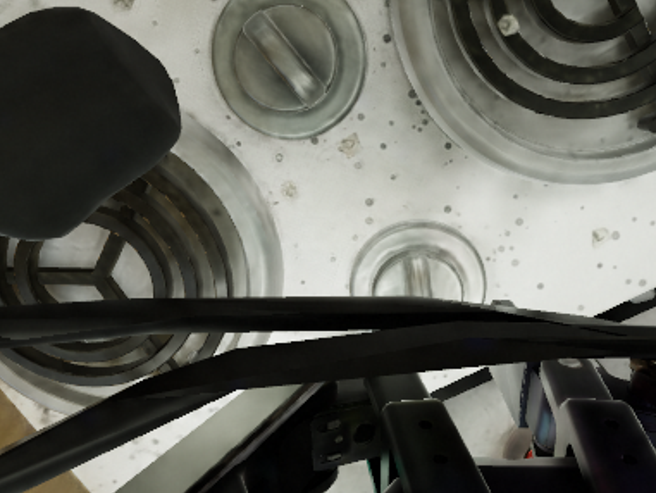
What distance along the pointing axis separates the jaws from the hob knob located at 267,49 (centimetres)? 2.5 centimeters
Is the hob knob located at 267,49 on the gripper's right or left side? Left
Is point 594,223 within a radius of 9.9 centimeters around the gripper fingertips? Return a boolean. True
What planar nudge makes the fingers point straight at point 252,49 (centimetres)? 6.3 centimeters left / 8.3 centimeters up
Would point 252,49 remain out ahead of the end effector after it moves 6 centimeters forward? Return a boolean. False
Which way in the onboard image, up or down, gets the tool pointing at the hob knob located at 267,49? Up
